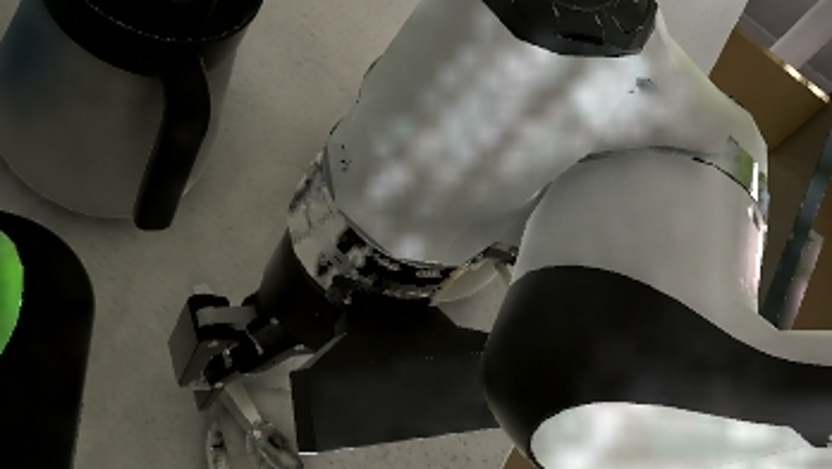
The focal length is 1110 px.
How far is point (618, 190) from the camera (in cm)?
42.2
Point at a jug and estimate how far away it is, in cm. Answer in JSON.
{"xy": [84, 144], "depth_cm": 69.0}
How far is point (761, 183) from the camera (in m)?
0.445
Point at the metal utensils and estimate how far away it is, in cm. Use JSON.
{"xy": [280, 465], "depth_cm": 72.2}
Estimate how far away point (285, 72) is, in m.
0.882
